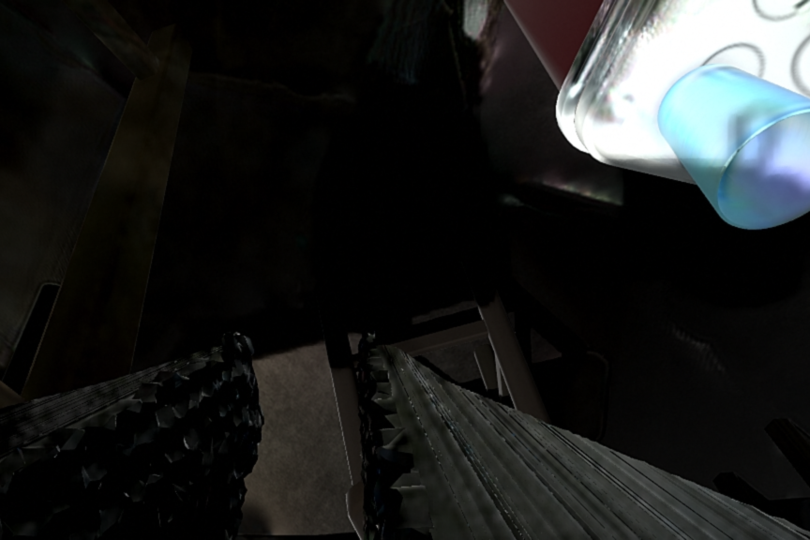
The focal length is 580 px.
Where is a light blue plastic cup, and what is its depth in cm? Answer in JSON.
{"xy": [710, 121], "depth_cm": 32.3}
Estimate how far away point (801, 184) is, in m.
0.334
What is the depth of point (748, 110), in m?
0.305
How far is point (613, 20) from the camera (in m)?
0.376
